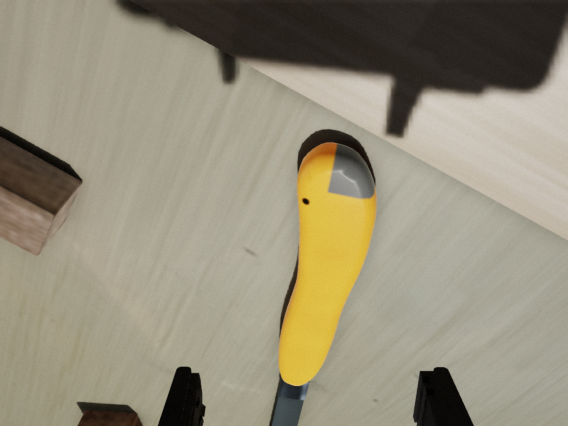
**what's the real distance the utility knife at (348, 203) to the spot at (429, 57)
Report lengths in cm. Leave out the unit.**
6.7

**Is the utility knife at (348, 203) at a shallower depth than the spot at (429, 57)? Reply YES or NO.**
NO

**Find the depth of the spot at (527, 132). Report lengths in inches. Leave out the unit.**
7.8

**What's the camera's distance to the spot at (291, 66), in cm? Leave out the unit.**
19.7

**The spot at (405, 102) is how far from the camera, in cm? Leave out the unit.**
19.8

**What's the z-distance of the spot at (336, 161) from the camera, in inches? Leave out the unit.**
8.6

